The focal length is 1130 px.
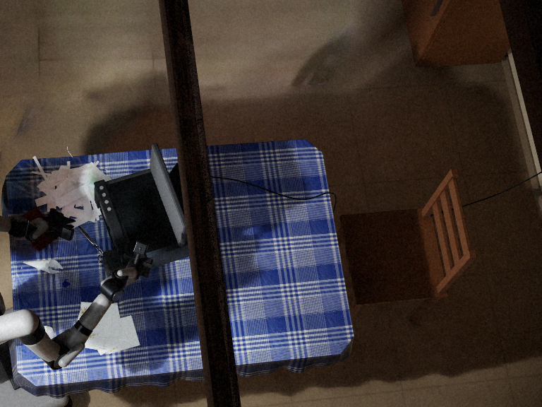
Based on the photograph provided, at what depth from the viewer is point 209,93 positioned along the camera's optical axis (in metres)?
5.418

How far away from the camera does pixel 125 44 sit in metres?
5.458

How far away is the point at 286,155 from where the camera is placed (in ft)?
14.871

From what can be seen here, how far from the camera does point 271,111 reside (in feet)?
17.804

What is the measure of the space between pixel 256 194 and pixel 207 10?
1495 millimetres

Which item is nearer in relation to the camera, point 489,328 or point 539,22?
point 539,22

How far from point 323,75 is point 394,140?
1.562ft

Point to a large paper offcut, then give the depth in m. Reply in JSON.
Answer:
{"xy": [73, 195], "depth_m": 4.323}

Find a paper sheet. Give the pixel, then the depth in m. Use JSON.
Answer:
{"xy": [115, 310], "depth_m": 4.185}

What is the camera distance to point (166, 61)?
8.035 ft

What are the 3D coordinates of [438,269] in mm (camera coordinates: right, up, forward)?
(705, -278, 4736)

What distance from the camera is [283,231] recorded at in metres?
4.404

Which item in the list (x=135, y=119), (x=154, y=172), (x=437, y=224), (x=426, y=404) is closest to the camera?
(x=154, y=172)

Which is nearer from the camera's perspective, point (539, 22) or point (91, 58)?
point (539, 22)

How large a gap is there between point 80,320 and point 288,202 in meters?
1.048

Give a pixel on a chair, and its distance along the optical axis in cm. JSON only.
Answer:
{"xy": [402, 273], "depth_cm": 470.8}

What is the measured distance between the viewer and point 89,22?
5.476 metres

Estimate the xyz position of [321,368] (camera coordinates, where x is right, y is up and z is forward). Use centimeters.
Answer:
(22.3, -72.8, 497.5)

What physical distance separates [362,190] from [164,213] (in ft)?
4.618

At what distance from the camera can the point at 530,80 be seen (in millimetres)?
2516
